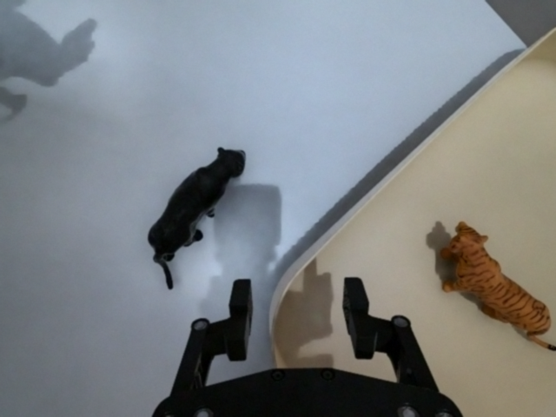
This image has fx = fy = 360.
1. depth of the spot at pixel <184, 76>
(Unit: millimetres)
286 mm.
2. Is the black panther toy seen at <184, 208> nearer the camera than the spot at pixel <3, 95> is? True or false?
True.
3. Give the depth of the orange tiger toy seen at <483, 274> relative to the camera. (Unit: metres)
0.238 m.
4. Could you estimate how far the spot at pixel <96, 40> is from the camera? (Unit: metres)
0.282 m.
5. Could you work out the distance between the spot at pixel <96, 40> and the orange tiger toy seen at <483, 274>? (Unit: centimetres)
33.0 cm.
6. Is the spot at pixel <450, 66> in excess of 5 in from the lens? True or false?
True.
